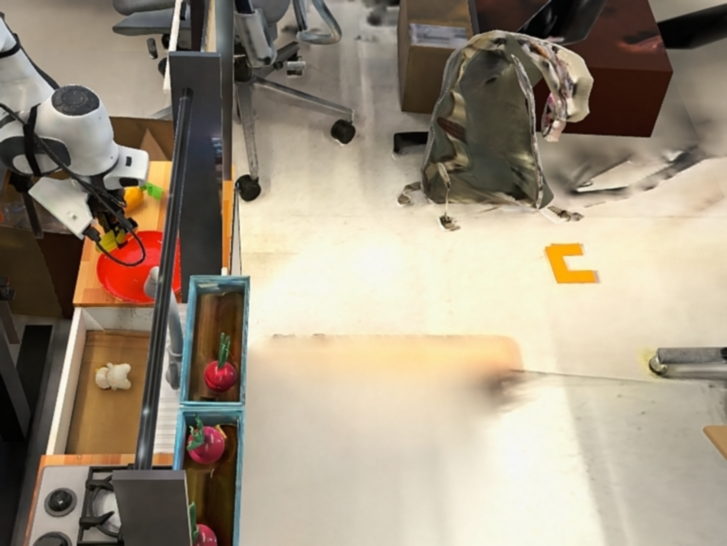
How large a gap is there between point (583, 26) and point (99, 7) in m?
1.702

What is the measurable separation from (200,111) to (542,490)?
1.254 metres

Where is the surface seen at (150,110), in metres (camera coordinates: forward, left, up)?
(3.110, 0.675, 0.513)

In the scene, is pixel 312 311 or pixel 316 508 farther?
pixel 312 311

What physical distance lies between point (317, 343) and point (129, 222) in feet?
2.965

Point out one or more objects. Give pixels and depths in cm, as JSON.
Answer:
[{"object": "white doll", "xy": [114, 373], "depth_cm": 177.2}, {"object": "red radish", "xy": [200, 442], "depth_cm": 141.6}]

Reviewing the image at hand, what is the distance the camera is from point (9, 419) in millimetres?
2151

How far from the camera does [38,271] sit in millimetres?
2342

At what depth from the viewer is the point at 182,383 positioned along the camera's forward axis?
1508 mm

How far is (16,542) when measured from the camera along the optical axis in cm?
208.9

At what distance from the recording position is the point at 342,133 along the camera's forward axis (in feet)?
9.881

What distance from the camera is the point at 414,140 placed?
9.874ft

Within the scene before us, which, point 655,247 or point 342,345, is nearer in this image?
point 342,345

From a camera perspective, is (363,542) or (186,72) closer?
(186,72)

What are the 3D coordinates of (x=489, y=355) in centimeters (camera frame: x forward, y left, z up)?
(252.2, -32.4, -21.2)

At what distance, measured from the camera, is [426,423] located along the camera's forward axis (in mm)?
2367

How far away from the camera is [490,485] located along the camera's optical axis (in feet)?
7.417

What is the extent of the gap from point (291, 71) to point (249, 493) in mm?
1557
